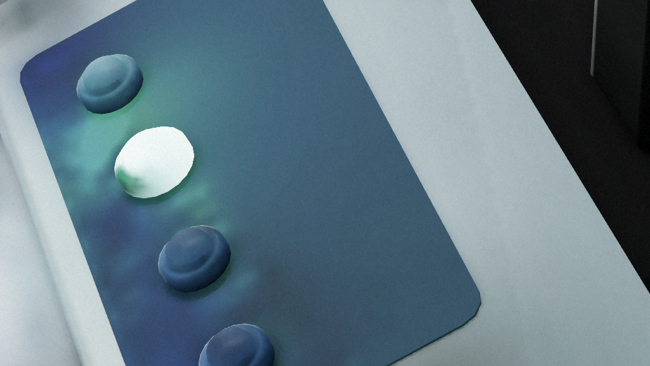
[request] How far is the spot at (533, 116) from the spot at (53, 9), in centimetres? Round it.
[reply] 23
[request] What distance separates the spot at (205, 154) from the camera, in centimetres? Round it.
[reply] 93
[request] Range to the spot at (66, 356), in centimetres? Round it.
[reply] 92
